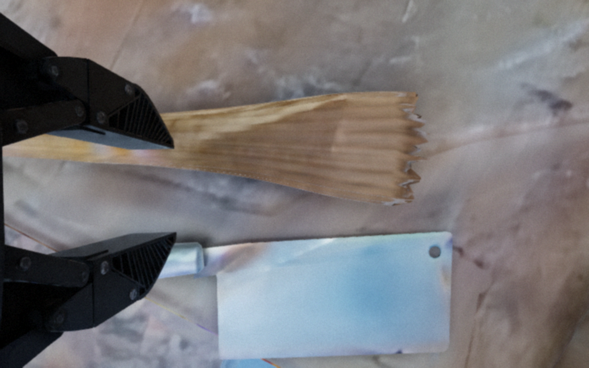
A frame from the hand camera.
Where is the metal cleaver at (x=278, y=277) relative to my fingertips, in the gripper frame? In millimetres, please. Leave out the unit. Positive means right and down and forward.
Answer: [63, 60, 62]
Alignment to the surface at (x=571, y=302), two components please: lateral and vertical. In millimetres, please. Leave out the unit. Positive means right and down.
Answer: [280, 78]
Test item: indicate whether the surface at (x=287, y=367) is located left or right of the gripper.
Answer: right
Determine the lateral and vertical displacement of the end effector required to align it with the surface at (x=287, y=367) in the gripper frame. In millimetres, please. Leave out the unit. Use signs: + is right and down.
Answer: [69, 131]
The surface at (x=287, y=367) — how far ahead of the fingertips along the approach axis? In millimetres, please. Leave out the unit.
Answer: 71
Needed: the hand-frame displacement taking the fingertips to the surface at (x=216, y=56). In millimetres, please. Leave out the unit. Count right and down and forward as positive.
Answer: [17, -104, 57]
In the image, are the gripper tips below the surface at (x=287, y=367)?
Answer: no
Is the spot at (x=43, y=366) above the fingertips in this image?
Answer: no
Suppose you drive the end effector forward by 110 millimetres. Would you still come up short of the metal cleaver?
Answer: no
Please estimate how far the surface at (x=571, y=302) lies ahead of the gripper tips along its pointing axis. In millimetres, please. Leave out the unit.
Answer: 77
